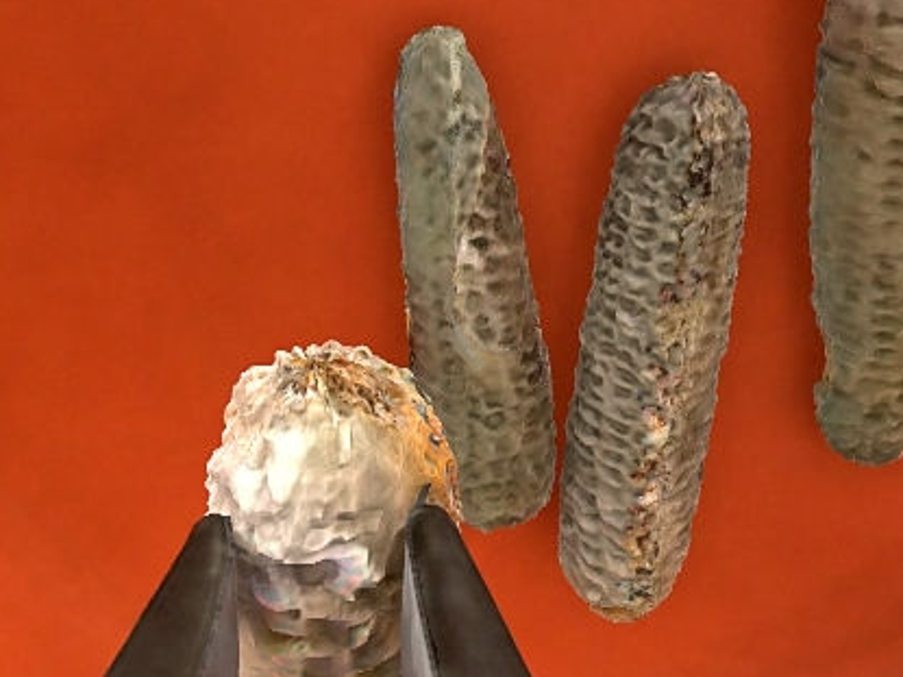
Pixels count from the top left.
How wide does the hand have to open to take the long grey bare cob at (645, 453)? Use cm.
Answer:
3 cm, roughly.
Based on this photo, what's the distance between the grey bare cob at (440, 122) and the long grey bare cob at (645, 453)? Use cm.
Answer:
It comes to 8 cm.
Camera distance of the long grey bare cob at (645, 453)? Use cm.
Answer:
About 18 cm from the camera.
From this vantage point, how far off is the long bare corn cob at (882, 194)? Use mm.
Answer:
Around 157 mm.
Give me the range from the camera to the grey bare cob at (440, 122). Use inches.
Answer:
6 in from the camera.
